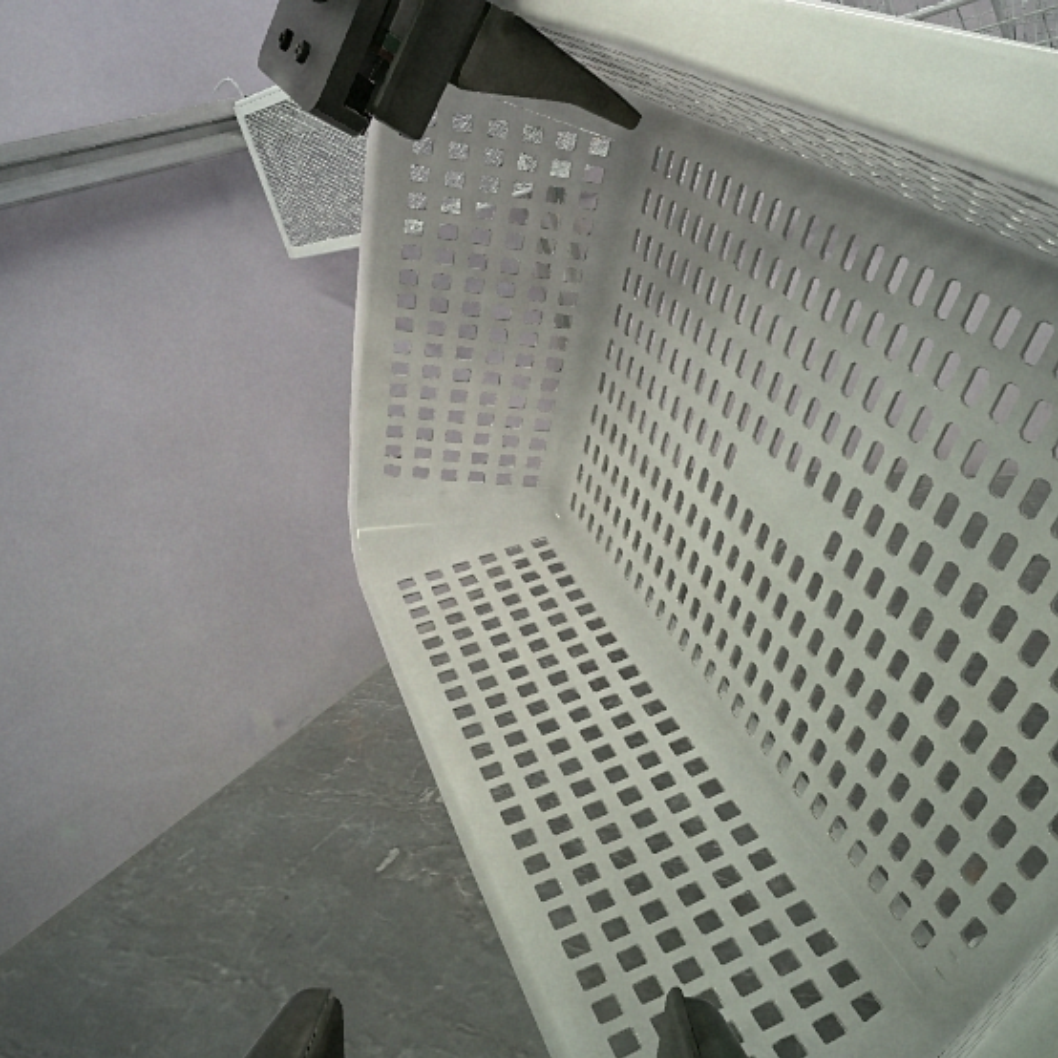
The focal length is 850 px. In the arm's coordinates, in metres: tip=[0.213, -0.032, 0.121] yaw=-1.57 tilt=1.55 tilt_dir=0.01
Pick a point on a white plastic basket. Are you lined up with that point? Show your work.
White plastic basket: pixel (959, 134)
Spot straight below the gripper: below the image
Gap right in the image ≈ 0.081 m
Gap up in the image ≈ 0.058 m
Image right, in the arm's axes = (cos(yaw), sin(yaw)) = (cos(-1.57), sin(-1.57)) = (0.001, -1.000)
Image up, in the arm's axes = (-sin(yaw), cos(yaw)) = (1.000, 0.001)
Move = gap right × image right + gap up × image up = 0.081 × (0.001, -1.000) + 0.058 × (1.000, 0.001) = (0.058, -0.081) m
New position = tip + move = (0.213, -0.032) + (0.058, -0.081) = (0.271, -0.113) m
Length of the move = √(0.058² + (-0.081)²) = 0.100 m
Lined up (within 0.02 m)? 0.100 ≥ 0.02, so no
